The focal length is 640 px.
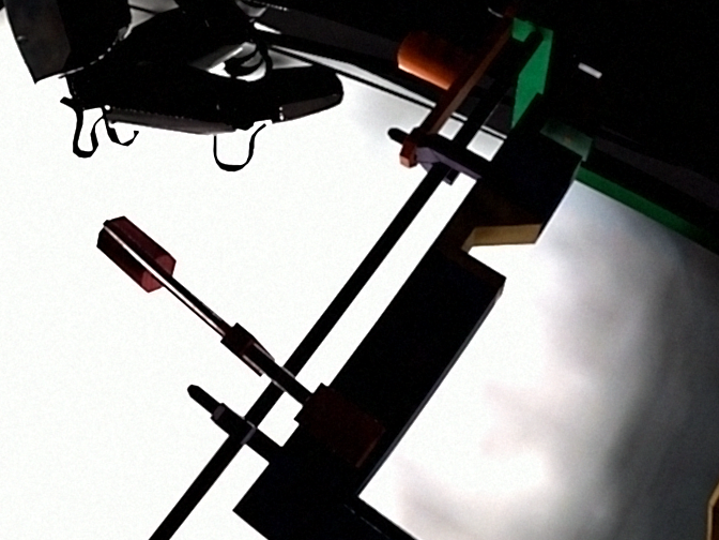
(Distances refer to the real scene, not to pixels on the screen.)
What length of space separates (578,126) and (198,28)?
0.16 meters

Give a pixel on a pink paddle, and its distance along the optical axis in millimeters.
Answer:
[143, 268], 244 millimeters

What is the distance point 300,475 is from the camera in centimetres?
20.7

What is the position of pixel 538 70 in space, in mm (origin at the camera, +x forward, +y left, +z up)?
(297, -89, 97)

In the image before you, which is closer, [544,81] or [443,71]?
[443,71]

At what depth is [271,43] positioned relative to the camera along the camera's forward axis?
1.728 feet

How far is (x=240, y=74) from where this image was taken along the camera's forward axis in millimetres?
272

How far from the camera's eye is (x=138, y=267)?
24.4 cm

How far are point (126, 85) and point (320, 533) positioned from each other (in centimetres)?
17.1

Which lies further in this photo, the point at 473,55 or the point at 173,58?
the point at 473,55

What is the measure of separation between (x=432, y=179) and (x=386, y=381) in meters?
0.08

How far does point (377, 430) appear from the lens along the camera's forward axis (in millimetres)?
200

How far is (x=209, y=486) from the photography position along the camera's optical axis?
216 millimetres

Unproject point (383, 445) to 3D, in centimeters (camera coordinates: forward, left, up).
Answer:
(20.8, -0.9, -5.8)

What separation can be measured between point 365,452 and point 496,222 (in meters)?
0.10

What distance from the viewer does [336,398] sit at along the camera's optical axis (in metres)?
0.21

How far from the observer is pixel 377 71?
544 mm

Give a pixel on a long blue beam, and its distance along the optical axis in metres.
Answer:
(329, 518), 0.191 metres

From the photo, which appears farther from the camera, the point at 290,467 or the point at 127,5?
the point at 127,5
